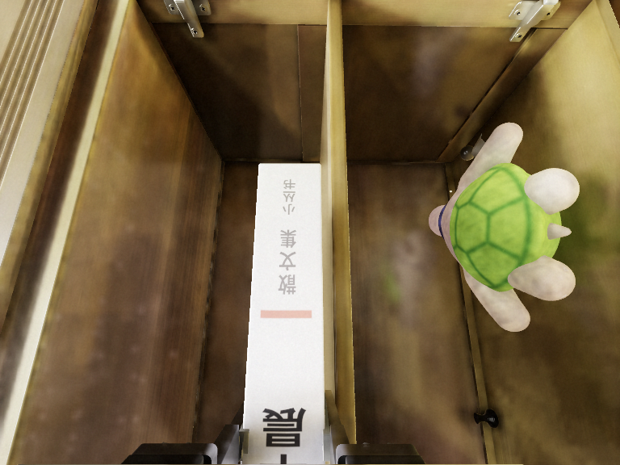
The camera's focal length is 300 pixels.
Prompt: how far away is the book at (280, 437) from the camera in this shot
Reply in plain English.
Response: It's 13.1 cm away.

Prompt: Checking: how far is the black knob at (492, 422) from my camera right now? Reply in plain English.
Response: Around 46.0 cm.

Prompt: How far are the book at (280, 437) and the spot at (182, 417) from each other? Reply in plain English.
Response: 39.3 cm

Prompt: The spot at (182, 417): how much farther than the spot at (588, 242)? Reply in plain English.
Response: 12.3 cm behind.

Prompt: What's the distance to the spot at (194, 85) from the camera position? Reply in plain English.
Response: 43.4 cm from the camera.

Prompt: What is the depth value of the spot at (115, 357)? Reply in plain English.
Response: The depth is 28.5 cm.

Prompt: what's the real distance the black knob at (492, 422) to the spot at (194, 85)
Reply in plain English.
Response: ~66.6 cm

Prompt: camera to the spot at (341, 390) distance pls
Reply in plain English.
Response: I'd say 20.1 cm.

